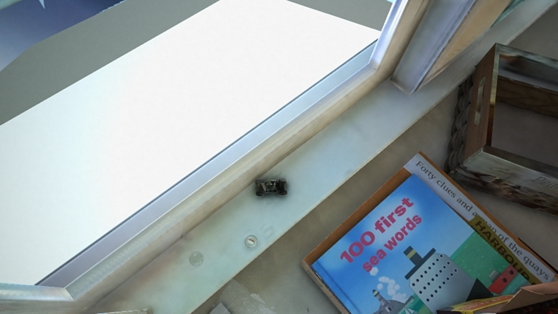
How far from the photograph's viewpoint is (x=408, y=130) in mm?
608

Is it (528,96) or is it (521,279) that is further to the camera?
(528,96)

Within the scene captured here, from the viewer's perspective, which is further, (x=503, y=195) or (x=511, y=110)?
(x=511, y=110)

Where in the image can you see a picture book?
[378, 271]

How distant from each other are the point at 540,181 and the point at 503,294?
159mm

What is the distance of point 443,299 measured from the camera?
0.444 meters

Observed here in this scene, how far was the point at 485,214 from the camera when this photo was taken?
1.634 feet

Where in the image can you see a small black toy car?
(270, 184)

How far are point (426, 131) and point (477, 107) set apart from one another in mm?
100

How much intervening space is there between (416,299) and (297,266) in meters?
0.166

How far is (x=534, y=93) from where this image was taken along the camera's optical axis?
1.886 ft

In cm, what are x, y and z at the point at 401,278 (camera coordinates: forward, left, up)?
(45.2, -16.0, -15.8)

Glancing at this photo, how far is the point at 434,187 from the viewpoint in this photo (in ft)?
1.680

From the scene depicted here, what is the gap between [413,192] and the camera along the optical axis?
49.8 centimetres

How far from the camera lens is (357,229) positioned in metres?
0.476

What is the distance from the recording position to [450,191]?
51.1 cm

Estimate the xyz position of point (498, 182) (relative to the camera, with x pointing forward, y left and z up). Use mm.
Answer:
(515, -324, -37)

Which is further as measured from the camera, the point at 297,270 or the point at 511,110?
the point at 511,110

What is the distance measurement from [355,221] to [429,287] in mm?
124
